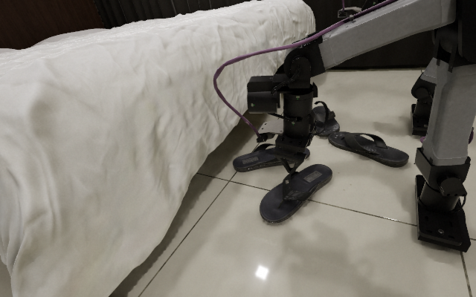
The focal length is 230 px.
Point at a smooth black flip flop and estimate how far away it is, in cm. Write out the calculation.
Pixel: (312, 176)
Edges: (283, 179), (304, 202)
Size in the image = √((304 − 283)² + (202 − 179)²) = 31 px
Actual size ≈ 9.2 cm
Depth = focal length × actual size ÷ size in the image = 230 × 9.2 ÷ 31 = 68.3 cm
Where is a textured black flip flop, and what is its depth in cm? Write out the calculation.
Pixel: (347, 139)
Edges: (332, 132), (408, 160)
Size in the image = √((408 − 332)² + (160 − 132)²) = 81 px
Actual size ≈ 26.6 cm
Depth = focal length × actual size ÷ size in the image = 230 × 26.6 ÷ 81 = 75.5 cm
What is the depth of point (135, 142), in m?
0.494
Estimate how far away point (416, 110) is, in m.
0.845
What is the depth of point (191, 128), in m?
0.628
